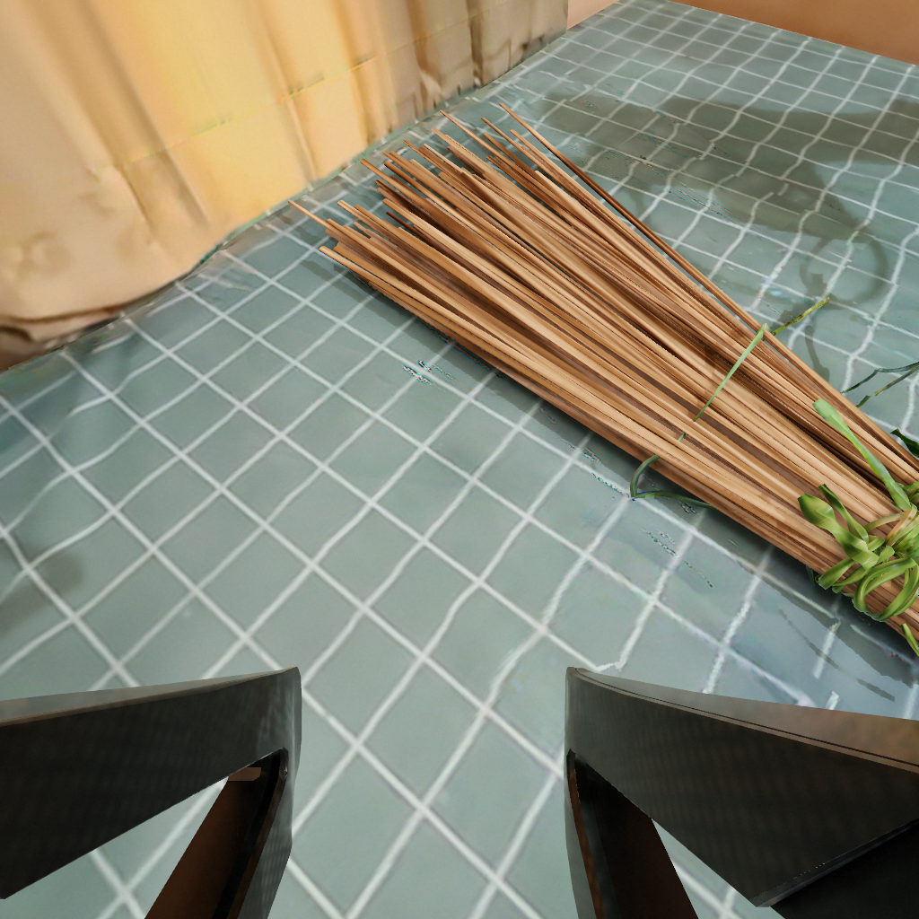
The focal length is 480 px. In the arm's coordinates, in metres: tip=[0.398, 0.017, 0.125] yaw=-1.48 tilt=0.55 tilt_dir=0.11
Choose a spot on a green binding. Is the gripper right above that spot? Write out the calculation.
Green binding: at (857, 548)
Spot straight below the gripper: (454, 733)
Offset right in the image ≈ 0.192 m
Offset up in the image ≈ 0.076 m
Image right, in the arm's axes = (cos(yaw), sin(yaw)) = (cos(-1.48), sin(-1.48)) = (0.091, -0.996)
Image up, in the arm's axes = (-sin(yaw), cos(yaw)) = (0.996, 0.091)
Move = offset right × image right + offset up × image up = 0.192 × (0.091, -0.996) + 0.076 × (0.996, 0.091) = (0.093, -0.184) m
Target = tip + move = (0.398, 0.017) + (0.093, -0.184) = (0.491, -0.167) m
Length of the move = √(0.093² + (-0.184)²) = 0.206 m
Lined up (within 0.02 m)? 0.206 ≥ 0.02, so no
